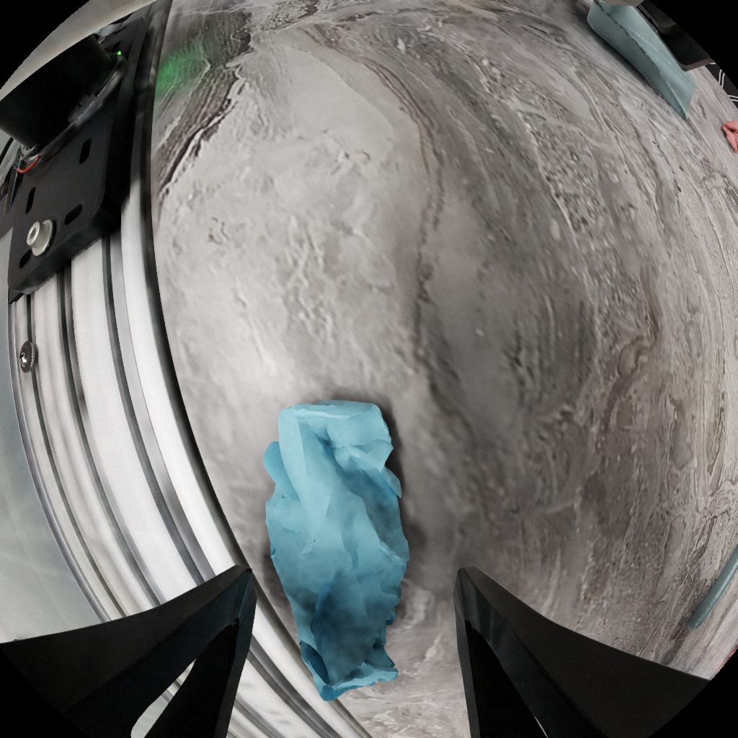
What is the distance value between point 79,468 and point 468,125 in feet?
0.623

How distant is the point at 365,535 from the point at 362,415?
1.07 inches

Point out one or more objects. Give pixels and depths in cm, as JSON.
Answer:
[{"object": "light blue paper scrap", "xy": [336, 579], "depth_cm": 6.4}]

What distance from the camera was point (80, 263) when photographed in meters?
0.082

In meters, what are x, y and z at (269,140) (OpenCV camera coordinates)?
(-0.034, -0.078, 0.086)

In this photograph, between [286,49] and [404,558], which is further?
[286,49]

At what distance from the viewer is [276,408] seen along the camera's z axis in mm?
84

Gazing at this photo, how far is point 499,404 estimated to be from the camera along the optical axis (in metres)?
0.084

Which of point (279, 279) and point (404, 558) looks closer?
point (404, 558)

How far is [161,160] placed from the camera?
86 mm

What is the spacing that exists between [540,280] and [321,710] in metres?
0.188

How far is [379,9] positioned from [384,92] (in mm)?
86

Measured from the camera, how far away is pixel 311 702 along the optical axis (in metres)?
0.079

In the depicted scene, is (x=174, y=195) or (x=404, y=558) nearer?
(x=404, y=558)

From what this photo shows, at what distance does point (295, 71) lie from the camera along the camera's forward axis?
0.087 m

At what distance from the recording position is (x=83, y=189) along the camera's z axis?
0.234 ft

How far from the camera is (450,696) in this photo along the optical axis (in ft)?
0.265

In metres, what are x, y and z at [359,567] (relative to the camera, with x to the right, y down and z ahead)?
(-0.002, 0.046, 0.064)
